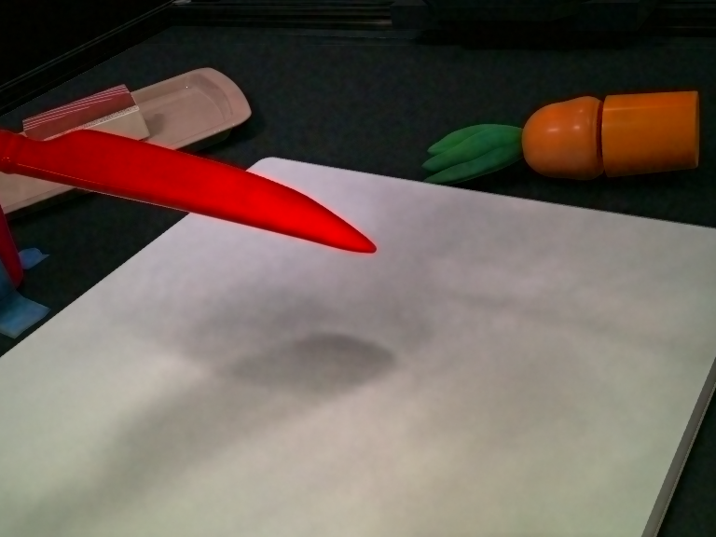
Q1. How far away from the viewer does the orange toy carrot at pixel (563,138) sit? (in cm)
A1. 32.7

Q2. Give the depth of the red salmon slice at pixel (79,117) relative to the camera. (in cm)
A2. 47.9

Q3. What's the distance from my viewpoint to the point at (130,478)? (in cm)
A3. 24.2

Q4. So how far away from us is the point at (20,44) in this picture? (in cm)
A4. 64.8

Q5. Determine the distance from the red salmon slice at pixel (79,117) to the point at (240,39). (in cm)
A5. 23.5

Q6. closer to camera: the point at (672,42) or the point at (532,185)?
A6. point at (532,185)

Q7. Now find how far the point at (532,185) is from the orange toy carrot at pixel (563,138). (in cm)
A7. 3.5

